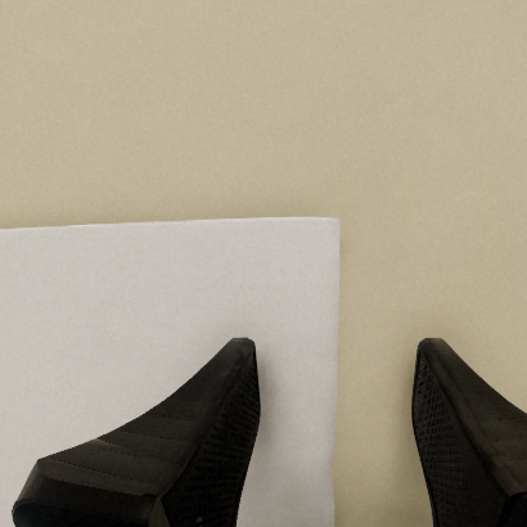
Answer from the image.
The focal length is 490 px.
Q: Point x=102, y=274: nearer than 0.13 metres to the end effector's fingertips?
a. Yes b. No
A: a.
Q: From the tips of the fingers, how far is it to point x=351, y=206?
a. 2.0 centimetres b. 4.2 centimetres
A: b.
